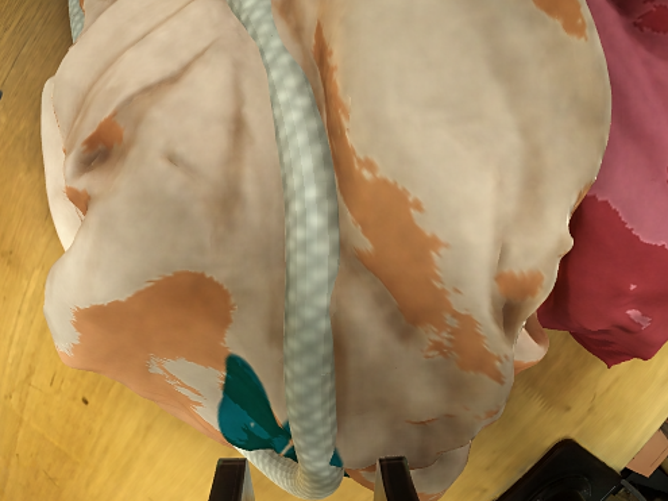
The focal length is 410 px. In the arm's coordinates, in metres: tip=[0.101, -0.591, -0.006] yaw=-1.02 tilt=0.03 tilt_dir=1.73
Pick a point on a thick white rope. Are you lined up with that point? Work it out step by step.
Thick white rope: at (312, 470)
Where the gripper would land: (317, 473)
Offset right in the picture ≈ -0.002 m
Offset up in the picture ≈ 0.001 m
Picture right, in the arm's axes = (cos(yaw), sin(yaw)) = (cos(-1.02), sin(-1.02)) = (0.523, -0.852)
Picture up, in the arm's axes = (-sin(yaw), cos(yaw)) = (0.852, 0.523)
Move = offset right × picture right + offset up × picture up = -0.002 × (0.523, -0.852) + 0.001 × (0.852, 0.523) = (0.000, 0.002) m
Target = tip + move = (0.101, -0.591) + (0.000, 0.002) = (0.101, -0.589) m
Distance to move = √(0.000² + 0.002²) = 0.002 m
Lined up (within 0.02 m)? 0.002 < 0.02, so yes
